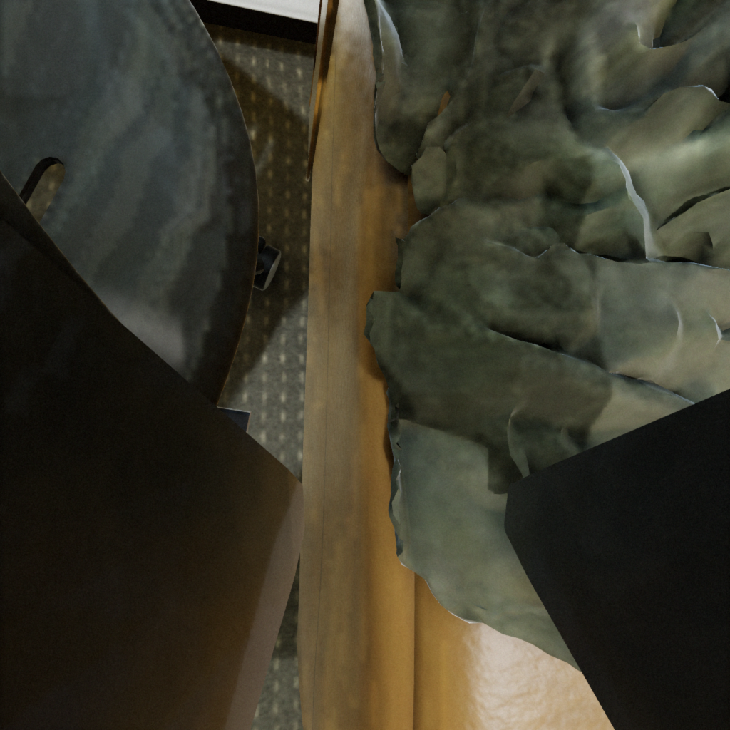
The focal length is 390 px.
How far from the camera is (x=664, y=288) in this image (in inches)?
3.59

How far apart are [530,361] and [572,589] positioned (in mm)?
47

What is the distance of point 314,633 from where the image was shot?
26.3 centimetres

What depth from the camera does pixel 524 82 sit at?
10.8cm

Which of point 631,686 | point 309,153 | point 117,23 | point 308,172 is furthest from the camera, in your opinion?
point 308,172

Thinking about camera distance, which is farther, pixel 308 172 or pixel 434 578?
pixel 308 172

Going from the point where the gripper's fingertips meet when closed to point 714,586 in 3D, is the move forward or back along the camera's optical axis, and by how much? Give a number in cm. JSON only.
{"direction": "back", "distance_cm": 5.0}

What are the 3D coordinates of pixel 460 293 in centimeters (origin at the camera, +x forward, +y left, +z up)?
(10.1, -2.4, 1.8)

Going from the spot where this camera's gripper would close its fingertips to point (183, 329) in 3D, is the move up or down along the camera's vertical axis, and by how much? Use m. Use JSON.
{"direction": "up", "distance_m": 0.039}

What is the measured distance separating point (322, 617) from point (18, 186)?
0.242 metres

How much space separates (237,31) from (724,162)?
720 mm

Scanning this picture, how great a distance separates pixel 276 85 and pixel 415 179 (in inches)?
24.14

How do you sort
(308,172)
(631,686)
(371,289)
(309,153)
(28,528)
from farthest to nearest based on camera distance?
1. (308,172)
2. (309,153)
3. (371,289)
4. (631,686)
5. (28,528)

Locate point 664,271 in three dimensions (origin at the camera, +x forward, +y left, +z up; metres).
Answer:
(0.092, -0.070, 0.022)

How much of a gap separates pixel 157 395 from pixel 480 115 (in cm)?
12.4

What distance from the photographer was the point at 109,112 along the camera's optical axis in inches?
3.37

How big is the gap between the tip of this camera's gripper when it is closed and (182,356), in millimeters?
62

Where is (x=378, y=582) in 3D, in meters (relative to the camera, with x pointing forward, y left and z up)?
(0.132, -0.005, -0.073)

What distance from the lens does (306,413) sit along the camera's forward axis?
1.361 feet

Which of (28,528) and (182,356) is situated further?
(182,356)

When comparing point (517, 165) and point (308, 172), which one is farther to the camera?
point (308, 172)

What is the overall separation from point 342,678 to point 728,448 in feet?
0.616

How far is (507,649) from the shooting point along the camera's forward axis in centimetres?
11.2

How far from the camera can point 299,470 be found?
1.789ft

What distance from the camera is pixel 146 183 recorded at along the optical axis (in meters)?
0.088

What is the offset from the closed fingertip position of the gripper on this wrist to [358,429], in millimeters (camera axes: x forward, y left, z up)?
(61, 11, 7)

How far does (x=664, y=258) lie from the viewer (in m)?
0.102
